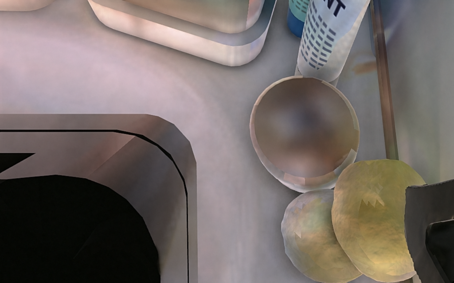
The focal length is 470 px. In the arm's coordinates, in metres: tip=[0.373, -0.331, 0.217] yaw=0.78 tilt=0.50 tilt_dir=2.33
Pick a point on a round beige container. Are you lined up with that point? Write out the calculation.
Round beige container: at (300, 146)
Going straight down, the gripper lands at: (219, 266)
Offset right in the image ≈ 0.044 m
Offset up in the image ≈ 0.059 m
Image right, in the arm's axes = (cos(yaw), sin(yaw)) = (cos(0.78), sin(0.78)) = (0.711, 0.703)
Image up, in the arm's axes = (-sin(yaw), cos(yaw)) = (-0.703, 0.711)
Move = offset right × image right + offset up × image up = 0.044 × (0.711, 0.703) + 0.059 × (-0.703, 0.711) = (-0.010, 0.073) m
Goal = tip + move = (0.373, -0.331) + (-0.010, 0.073) = (0.363, -0.258) m
Distance to move = √((-0.010)² + 0.073²) = 0.074 m
Lined up (within 0.02 m)? 0.074 ≥ 0.02, so no
